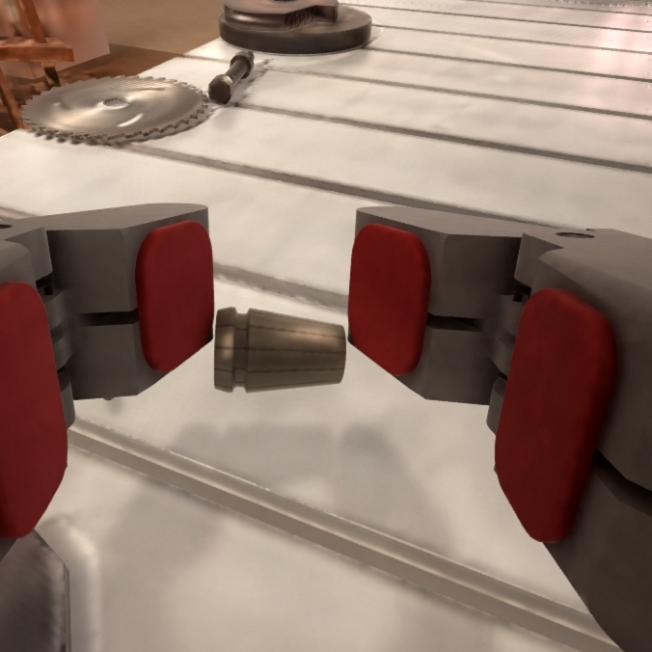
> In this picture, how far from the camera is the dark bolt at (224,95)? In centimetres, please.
Close to 34.2cm.
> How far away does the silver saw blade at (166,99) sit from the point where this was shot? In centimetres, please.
Maybe 34.3cm.
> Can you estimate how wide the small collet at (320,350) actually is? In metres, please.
Best guess: 0.020m.
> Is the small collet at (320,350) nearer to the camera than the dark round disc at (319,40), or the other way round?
The small collet is the nearer one.
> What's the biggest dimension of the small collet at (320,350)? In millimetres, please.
That's around 34mm.
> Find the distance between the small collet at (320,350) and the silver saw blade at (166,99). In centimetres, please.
My estimate is 28.5cm.
